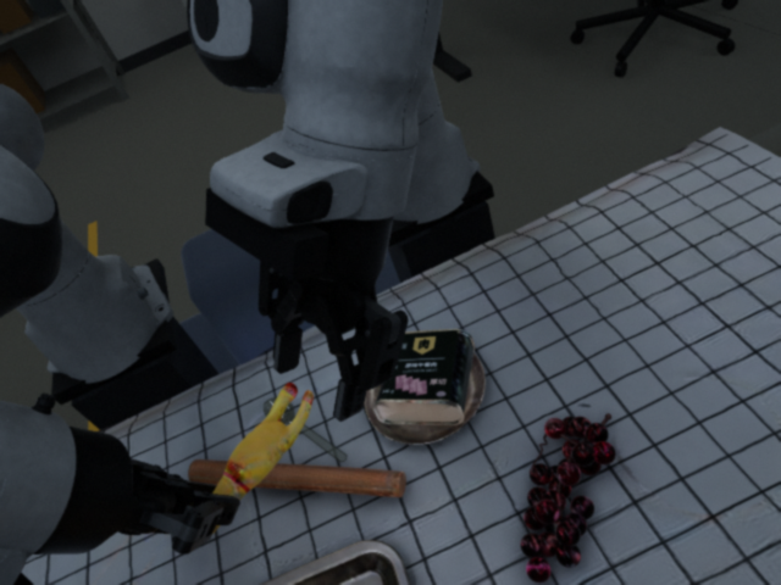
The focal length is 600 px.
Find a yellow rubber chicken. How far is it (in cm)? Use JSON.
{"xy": [270, 440], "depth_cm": 51.0}
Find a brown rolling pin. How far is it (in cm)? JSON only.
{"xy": [337, 479], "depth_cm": 59.9}
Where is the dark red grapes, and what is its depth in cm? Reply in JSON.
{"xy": [570, 527], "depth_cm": 49.8}
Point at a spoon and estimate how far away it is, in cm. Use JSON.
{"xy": [341, 457], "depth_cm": 64.1}
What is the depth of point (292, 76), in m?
0.364
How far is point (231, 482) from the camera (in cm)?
49.5
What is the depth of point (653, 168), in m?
0.822
